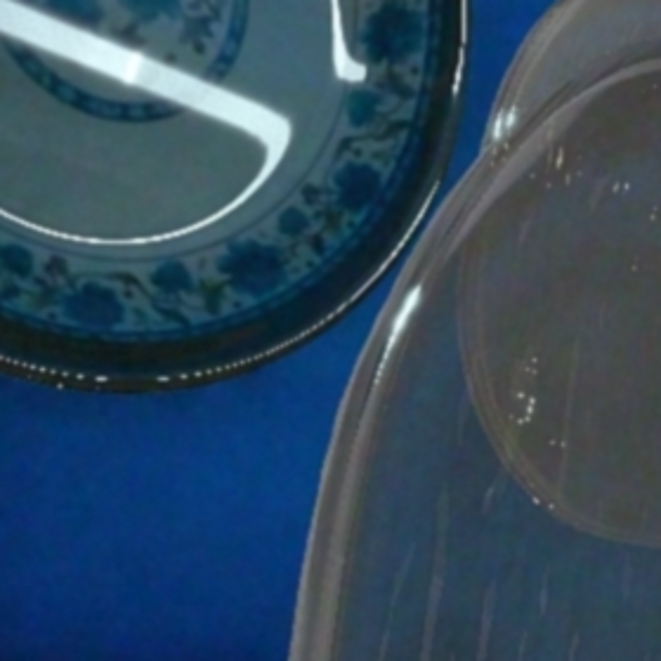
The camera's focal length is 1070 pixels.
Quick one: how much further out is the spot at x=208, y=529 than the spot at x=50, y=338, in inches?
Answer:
1.6
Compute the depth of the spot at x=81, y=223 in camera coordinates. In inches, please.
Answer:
7.7
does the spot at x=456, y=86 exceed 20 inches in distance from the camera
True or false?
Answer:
False.
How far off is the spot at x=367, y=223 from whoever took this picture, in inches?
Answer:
8.7
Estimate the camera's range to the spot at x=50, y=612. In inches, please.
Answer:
8.1
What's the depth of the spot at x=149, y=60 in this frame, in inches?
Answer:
8.0
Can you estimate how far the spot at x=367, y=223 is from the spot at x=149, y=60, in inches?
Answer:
2.1
